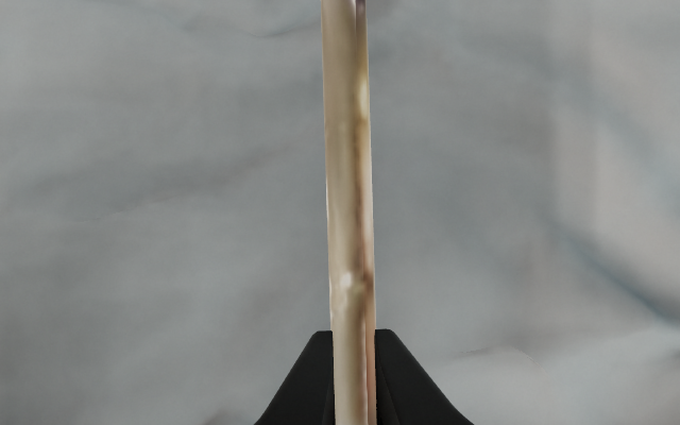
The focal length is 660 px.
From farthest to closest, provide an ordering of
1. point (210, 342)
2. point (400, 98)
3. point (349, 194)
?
point (400, 98), point (210, 342), point (349, 194)

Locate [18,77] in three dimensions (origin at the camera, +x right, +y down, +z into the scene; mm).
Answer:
(-104, -44, 213)

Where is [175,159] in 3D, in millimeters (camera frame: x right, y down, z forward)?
(-53, -17, 210)

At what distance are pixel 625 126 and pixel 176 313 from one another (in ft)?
0.496

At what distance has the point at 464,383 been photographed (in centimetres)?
19.2

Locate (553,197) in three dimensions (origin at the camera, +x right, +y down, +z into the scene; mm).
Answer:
(67, -5, 207)

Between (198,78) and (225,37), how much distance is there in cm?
1.7

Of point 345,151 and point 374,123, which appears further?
point 374,123

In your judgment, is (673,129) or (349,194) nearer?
(349,194)

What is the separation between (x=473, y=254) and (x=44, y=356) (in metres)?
0.130

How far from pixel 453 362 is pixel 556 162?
0.236ft

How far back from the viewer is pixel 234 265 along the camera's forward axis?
0.201 meters

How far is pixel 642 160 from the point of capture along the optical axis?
204mm

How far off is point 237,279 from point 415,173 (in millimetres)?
65

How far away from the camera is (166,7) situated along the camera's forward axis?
0.725 ft

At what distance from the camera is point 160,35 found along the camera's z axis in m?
0.216

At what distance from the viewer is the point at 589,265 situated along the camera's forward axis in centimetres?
20.0

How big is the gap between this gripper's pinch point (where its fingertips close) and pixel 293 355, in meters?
0.081

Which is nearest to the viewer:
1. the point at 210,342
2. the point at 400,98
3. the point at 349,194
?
the point at 349,194

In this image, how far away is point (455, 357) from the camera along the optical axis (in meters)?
0.194

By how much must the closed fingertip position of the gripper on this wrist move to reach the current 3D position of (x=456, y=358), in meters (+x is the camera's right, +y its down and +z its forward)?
(0.032, 0.017, 0.077)

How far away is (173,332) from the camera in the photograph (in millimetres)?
195

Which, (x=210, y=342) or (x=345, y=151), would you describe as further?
(x=210, y=342)

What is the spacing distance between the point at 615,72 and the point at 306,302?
0.125 m

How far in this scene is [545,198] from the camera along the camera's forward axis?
0.207 m

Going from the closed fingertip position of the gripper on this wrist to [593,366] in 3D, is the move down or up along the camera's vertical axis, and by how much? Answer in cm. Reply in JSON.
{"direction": "down", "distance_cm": 1.9}

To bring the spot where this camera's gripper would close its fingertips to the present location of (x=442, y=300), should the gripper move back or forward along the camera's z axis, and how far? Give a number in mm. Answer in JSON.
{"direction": "forward", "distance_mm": 82}
